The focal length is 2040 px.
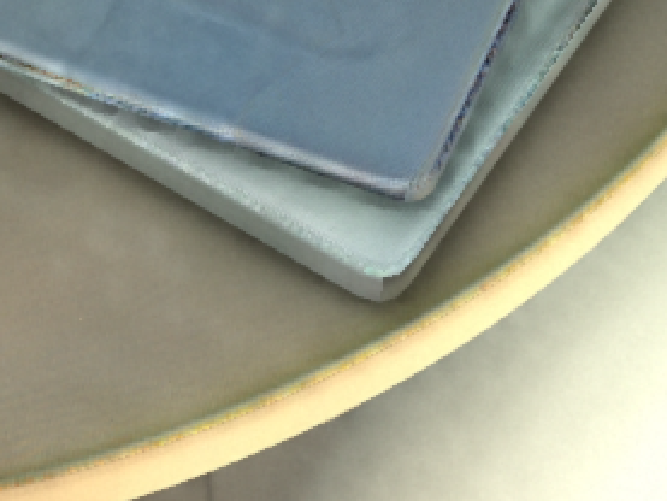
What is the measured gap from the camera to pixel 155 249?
82.4 cm

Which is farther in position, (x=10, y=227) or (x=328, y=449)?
(x=328, y=449)

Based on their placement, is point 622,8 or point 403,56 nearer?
point 403,56

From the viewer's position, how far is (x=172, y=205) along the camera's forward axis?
0.836m

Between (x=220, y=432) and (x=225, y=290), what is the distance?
6.0cm

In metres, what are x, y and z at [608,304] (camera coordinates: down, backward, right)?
(0.047, -1.757, 0.236)

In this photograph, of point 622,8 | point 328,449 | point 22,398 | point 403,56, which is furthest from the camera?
point 328,449

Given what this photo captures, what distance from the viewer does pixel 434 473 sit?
1659mm

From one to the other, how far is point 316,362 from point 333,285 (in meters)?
0.036

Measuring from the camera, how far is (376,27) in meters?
0.846

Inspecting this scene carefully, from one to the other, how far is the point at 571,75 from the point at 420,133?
103mm

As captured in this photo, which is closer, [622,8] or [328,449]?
[622,8]

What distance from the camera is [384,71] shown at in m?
0.832

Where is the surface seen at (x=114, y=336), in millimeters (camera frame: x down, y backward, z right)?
(34, -801, -86)

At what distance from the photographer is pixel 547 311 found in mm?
1749

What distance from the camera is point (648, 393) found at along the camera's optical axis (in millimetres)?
1713

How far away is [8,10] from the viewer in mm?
832

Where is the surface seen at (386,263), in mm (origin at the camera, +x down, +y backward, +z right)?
(5, -801, 21)

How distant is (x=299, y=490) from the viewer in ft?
5.386

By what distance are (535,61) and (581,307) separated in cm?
91.0

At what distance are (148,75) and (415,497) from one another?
88.0 cm

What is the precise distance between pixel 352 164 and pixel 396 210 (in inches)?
1.05

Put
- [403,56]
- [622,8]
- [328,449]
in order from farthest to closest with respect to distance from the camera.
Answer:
[328,449], [622,8], [403,56]
